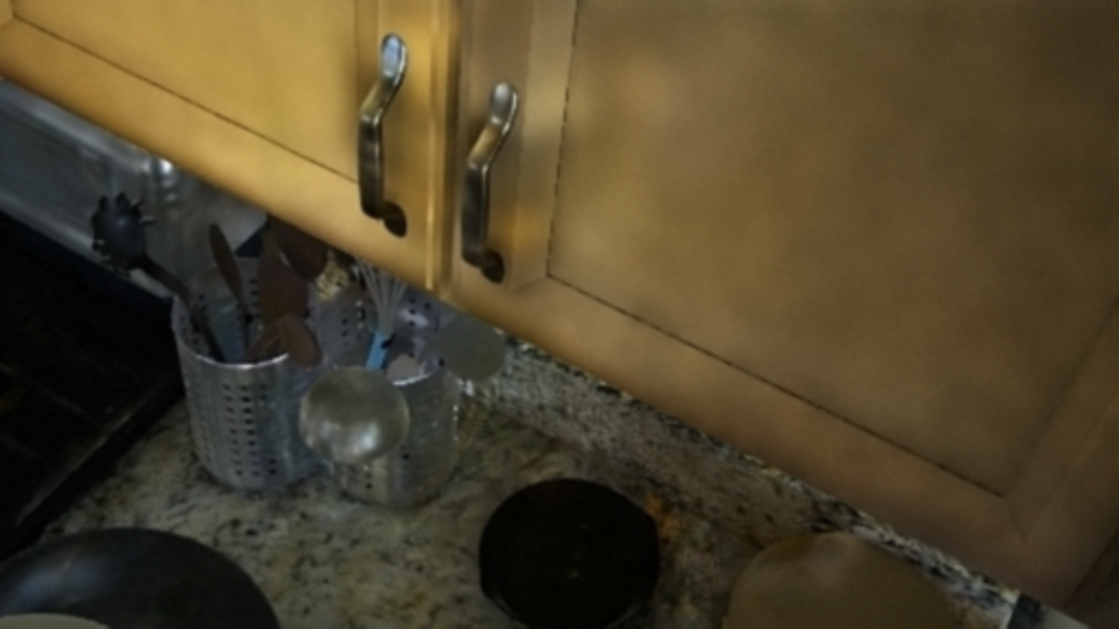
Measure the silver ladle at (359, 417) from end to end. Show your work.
Physical size ~ 8.1 cm
Edges: (299, 417), (408, 417)
Apparent size = 408 - 299 = 109 px
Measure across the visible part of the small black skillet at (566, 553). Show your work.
Physical size ~ 15.7 cm
Edges: (479, 553), (659, 553)
Apparent size = 659 - 479 = 180 px
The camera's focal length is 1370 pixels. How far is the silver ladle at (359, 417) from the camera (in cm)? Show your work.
Depth = focal length * physical size / apparent size = 1370 * 8.1 / 109 = 101.8 cm
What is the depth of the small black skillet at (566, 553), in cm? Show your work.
Depth = focal length * physical size / apparent size = 1370 * 15.7 / 180 = 119.5 cm
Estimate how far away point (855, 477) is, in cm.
64.9
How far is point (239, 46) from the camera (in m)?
0.695
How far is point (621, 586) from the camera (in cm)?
119.7
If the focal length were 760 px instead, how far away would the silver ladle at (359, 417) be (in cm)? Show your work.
Depth = focal length * physical size / apparent size = 760 * 8.1 / 109 = 56.5 cm
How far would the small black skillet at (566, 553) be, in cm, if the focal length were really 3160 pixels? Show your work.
Depth = focal length * physical size / apparent size = 3160 * 15.7 / 180 = 275.6 cm
